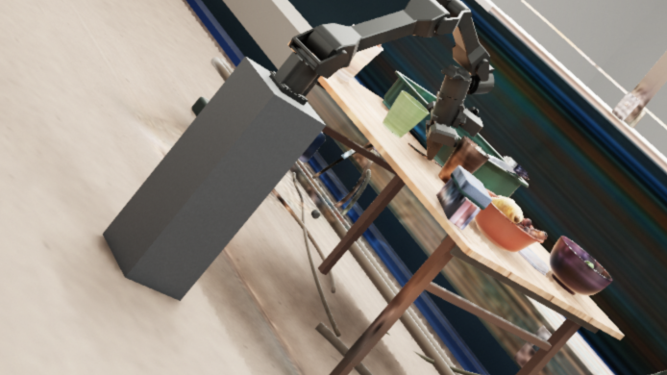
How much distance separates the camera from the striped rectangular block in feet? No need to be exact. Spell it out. Eight feet
